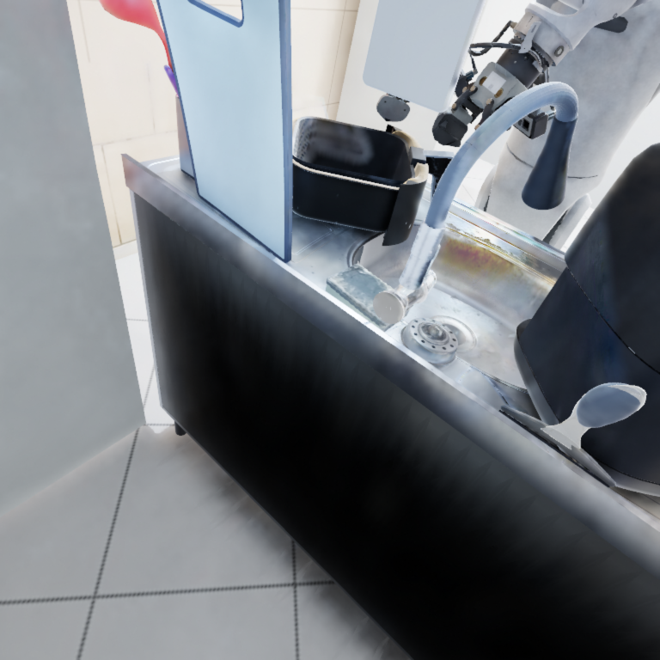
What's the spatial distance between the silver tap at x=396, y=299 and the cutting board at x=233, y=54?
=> 331 millimeters
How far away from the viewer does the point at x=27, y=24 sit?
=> 565 millimeters
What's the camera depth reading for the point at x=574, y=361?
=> 466 millimeters
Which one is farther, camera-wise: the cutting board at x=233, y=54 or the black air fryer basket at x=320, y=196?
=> The black air fryer basket
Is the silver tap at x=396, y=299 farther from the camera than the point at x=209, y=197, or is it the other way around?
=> The point at x=209, y=197
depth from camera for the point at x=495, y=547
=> 571 millimeters
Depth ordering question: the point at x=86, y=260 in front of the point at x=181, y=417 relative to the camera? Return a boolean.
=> True
